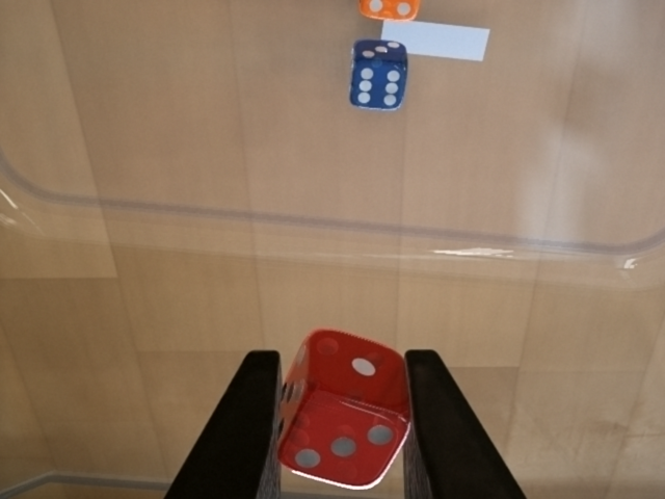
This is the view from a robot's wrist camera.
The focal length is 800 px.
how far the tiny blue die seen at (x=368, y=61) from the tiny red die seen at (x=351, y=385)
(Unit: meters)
That's roughly 0.120 meters.
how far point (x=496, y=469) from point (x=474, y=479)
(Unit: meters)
That's roughly 0.003 meters.
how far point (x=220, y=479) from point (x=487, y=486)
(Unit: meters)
That's roughly 0.028 meters.
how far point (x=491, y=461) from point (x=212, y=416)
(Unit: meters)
That's roughly 0.032 meters.
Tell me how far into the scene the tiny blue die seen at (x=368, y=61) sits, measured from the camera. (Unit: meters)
I'd say 0.197 meters.
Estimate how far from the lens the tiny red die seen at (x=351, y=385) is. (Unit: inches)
It's roughly 3.7 inches from the lens.
